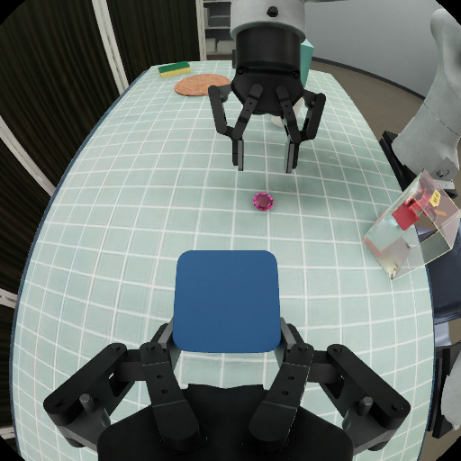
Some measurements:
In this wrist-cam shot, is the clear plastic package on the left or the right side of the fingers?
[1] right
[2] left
1
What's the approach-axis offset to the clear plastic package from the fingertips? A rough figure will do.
3 centimeters
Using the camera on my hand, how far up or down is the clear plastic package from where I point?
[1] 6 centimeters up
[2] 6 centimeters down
1
